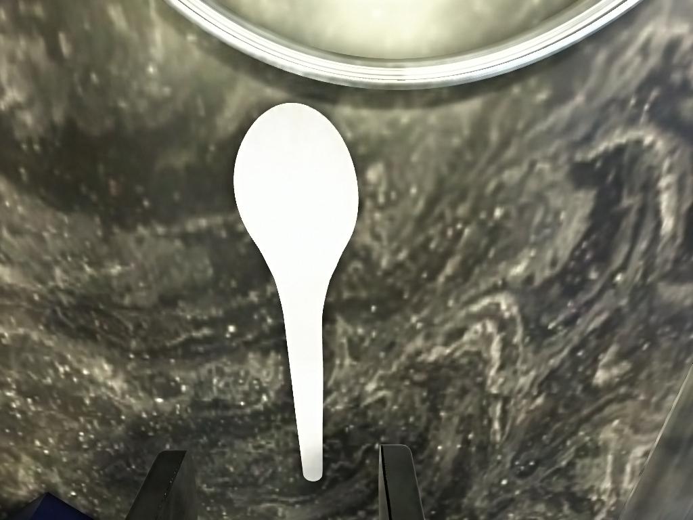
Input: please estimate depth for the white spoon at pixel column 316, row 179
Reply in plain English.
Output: Judging by eye, the white spoon at pixel column 316, row 179 is 14.5 centimetres from the camera.
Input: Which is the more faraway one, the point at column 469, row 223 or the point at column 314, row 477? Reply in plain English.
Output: For the point at column 469, row 223 versus the point at column 314, row 477, the deeper object is the point at column 314, row 477.
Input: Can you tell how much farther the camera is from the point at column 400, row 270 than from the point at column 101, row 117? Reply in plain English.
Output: Relative to the point at column 101, row 117, the point at column 400, row 270 is further back by 2.3 centimetres.
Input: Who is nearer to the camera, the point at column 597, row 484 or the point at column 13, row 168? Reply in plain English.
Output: Comparing the point at column 597, row 484 with the point at column 13, row 168, the nearer to the camera is the point at column 13, row 168.
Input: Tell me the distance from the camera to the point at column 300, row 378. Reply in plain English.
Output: From where the picture was taken, the point at column 300, row 378 is about 17.5 centimetres away.
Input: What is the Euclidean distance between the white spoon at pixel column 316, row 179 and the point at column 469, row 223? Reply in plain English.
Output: Between the white spoon at pixel column 316, row 179 and the point at column 469, row 223, the distance is 4.8 centimetres.
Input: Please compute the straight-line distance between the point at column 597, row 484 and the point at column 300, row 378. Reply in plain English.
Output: The distance of the point at column 597, row 484 from the point at column 300, row 378 is about 13.3 centimetres.
